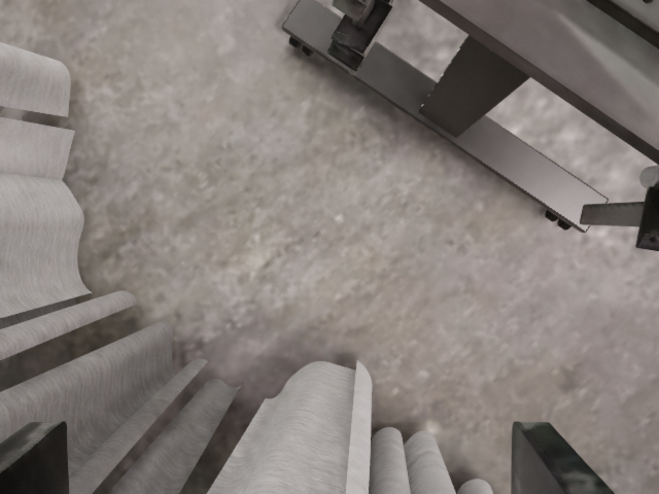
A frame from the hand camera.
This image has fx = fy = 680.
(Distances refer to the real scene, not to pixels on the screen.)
Prompt: How much distance lies between pixel [222, 195] and pixel [323, 464], point to point?
Response: 60.2 cm.

Prompt: distance from pixel [174, 142] to pixel [630, 162]?
Response: 82.5 cm.

Prompt: what is distance of pixel [222, 195] to the camera
Response: 123.6 cm.

Prompt: Distance of pixel [323, 464] from the lens?
Response: 78.1 cm.

Prompt: Okay, how far behind pixel [564, 480] does pixel [174, 142] sit?
Response: 113.1 cm.

Prompt: i need the depth for pixel [630, 162]
Response: 121.9 cm.

Prompt: Compute the norm of the vector from pixel [58, 457] to pixel [416, 472].
Response: 97.7 cm.

